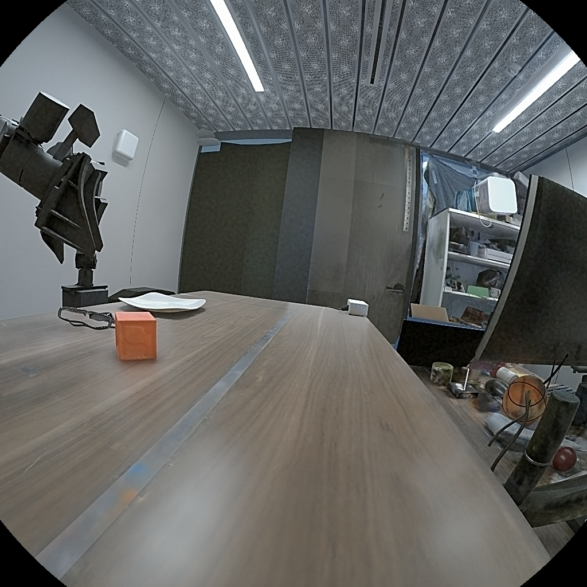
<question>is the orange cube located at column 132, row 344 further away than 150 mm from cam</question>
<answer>Yes.</answer>
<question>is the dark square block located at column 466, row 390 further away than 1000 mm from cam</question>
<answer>No.</answer>
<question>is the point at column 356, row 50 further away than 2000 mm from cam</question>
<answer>No.</answer>
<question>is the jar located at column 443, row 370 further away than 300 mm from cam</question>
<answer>Yes.</answer>
